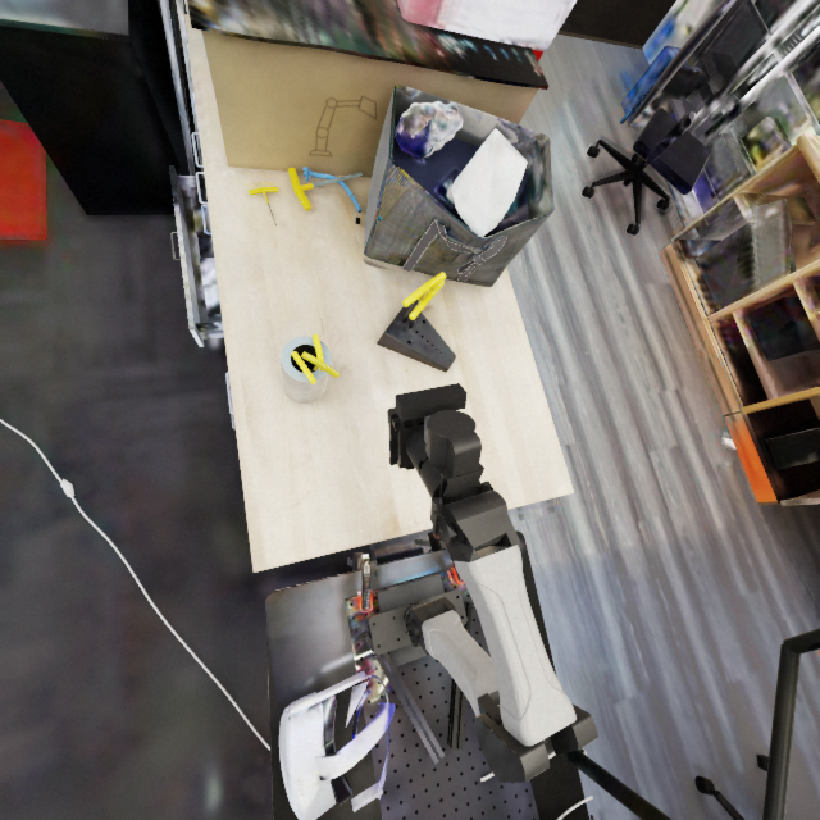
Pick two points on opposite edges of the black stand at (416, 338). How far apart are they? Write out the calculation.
True span ≈ 19.0 cm
Opposite edges: (392, 322), (452, 362)
Apparent span = √((452 - 392)² + (362 - 322)²) = 72 px
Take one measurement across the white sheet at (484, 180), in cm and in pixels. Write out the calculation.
True span ≈ 12.7 cm
Opposite edges: (466, 166), (512, 201)
Apparent span = √((512 - 466)² + (201 - 166)²) = 58 px
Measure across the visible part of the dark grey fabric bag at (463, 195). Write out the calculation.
True span ≈ 41.9 cm
Opposite edges: (373, 169), (547, 219)
Apparent span = √((547 - 373)² + (219 - 169)²) = 181 px
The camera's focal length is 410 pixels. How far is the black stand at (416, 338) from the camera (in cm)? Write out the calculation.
Distance from the camera = focal length × true span / apparent span = 410 × 19.0 / 72 = 108.2 cm
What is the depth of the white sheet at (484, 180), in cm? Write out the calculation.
Distance from the camera = focal length × true span / apparent span = 410 × 12.7 / 58 = 89.8 cm
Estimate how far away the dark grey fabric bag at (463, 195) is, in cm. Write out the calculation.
Distance from the camera = focal length × true span / apparent span = 410 × 41.9 / 181 = 94.9 cm
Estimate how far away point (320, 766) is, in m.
0.673
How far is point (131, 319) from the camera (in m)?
1.744
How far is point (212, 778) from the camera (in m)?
1.405
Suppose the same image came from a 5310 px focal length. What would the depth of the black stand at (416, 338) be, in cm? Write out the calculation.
Distance from the camera = focal length × true span / apparent span = 5310 × 19.0 / 72 = 1401.2 cm
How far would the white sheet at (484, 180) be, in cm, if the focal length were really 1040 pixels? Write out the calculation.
Distance from the camera = focal length × true span / apparent span = 1040 × 12.7 / 58 = 227.7 cm
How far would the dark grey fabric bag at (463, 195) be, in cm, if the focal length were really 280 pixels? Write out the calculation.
Distance from the camera = focal length × true span / apparent span = 280 × 41.9 / 181 = 64.8 cm
